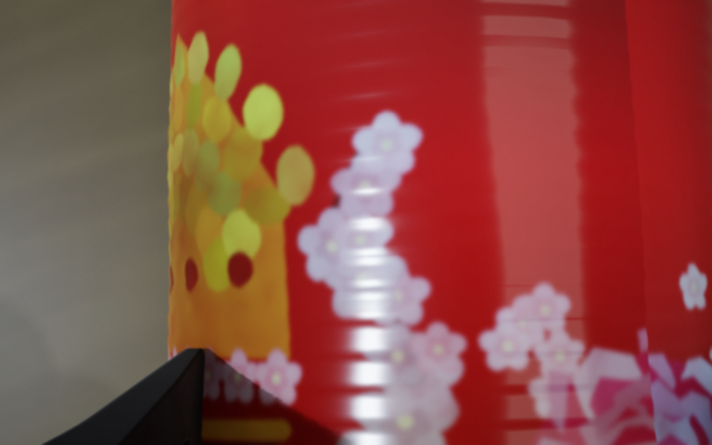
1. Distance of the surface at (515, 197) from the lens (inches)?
Roughly 4 in
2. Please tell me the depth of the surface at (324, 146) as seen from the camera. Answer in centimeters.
Roughly 11 cm
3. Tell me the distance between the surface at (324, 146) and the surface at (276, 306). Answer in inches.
Roughly 1 in
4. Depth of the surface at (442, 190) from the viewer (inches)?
Roughly 4 in
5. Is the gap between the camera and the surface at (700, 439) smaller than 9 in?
Yes
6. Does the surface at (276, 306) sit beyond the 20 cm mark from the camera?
No
